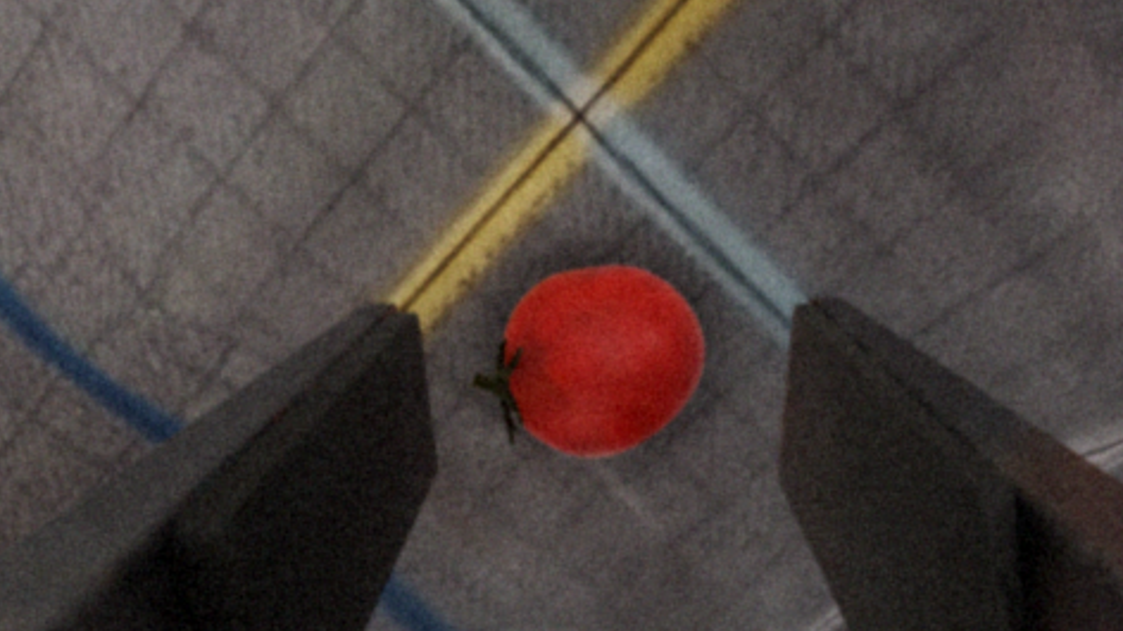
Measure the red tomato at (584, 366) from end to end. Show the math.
True size ≈ 3.3 cm
Edges: (504, 421), (682, 300)
Size in pixels = √((682 − 504)² + (421 − 300)²) = 215 px
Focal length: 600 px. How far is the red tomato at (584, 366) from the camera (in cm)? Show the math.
Depth = focal length × true size / size in pixels = 600 × 3.3 / 215 = 9.2 cm
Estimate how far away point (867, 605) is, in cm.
5.2
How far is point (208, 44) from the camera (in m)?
0.101
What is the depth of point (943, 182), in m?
0.102
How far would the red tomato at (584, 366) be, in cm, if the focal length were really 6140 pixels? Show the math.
Depth = focal length × true size / size in pixels = 6140 × 3.3 / 215 = 94.2 cm
